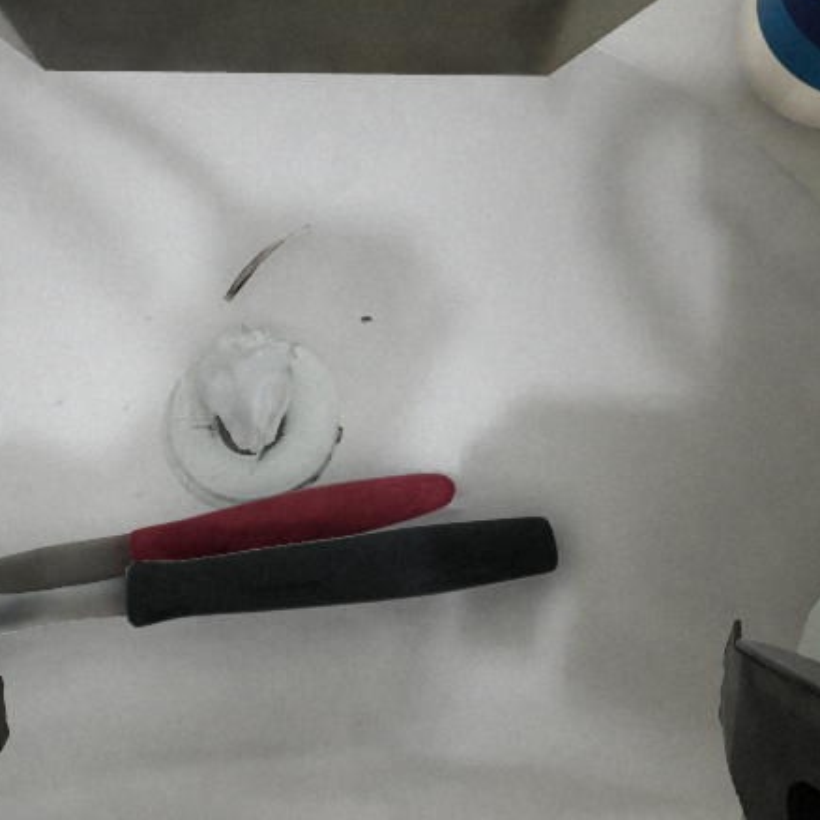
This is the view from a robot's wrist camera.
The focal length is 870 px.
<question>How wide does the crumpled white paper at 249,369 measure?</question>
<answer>3 centimeters</answer>
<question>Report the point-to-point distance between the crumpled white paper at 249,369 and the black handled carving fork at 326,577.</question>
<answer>8 centimeters</answer>
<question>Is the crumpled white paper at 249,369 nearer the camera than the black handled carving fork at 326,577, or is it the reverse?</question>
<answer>the black handled carving fork</answer>
